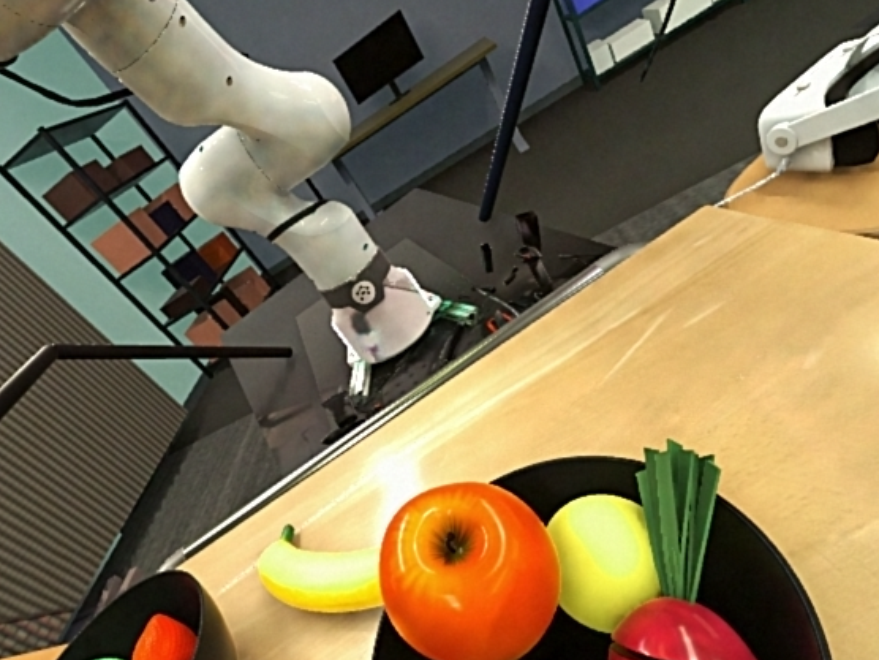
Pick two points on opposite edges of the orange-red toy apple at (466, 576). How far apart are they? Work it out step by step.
Real span ≈ 7.3 cm
Edges: (377, 576), (560, 576)
Apparent span = 560 − 377 = 183 px
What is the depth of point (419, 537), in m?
0.204
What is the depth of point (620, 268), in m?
0.459
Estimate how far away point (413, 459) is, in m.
0.424
